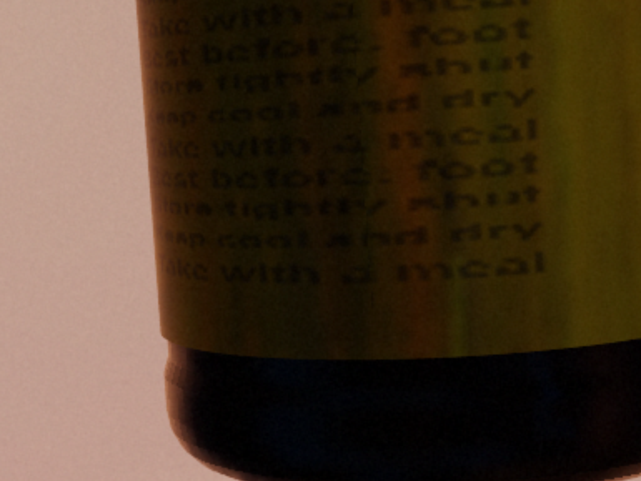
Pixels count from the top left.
what depth is the dark bottle at x=378, y=82 at
Depth: 13.7 cm.
How much distance separates the camera from the point at x=252, y=195?
Maybe 14.3 cm.
What's the depth of the point at x=526, y=114 in this frame?
About 13.8 cm from the camera.
Work out how far the dark bottle at x=378, y=82 is from the point at x=292, y=438.
roughly 2.8 cm
What's the length of the vector from the point at x=428, y=45 to the point at x=526, y=114?
It's about 0.9 cm.
What's the z-distance of the point at x=490, y=408 from the camera?
The camera is 13.9 cm from the point at x=490, y=408.
If you measured straight from the point at x=490, y=408 to the point at x=626, y=463 with a ruler, what would you get?
It's about 1.2 cm.
